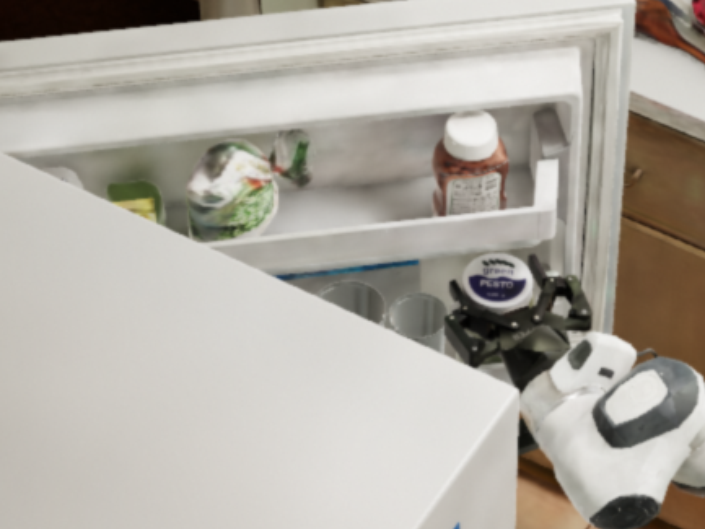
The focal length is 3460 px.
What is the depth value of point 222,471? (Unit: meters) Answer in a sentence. Seen from the camera, point 222,471 lies at a depth of 3.07 meters.
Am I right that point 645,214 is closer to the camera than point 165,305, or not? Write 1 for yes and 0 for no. 0
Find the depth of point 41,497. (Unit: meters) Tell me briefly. In camera coordinates, point 41,497 has a depth of 3.05 meters.
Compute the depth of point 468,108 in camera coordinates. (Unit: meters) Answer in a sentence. From the viewpoint of this photo, point 468,108 is 3.45 meters away.
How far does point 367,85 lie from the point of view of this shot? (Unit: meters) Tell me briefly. The z-distance from the camera to point 367,85 is 3.45 meters.
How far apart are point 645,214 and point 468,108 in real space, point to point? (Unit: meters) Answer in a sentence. Taking depth into account, point 645,214 and point 468,108 are 1.11 meters apart.
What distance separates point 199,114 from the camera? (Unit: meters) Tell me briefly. Looking through the camera, point 199,114 is about 3.43 meters away.
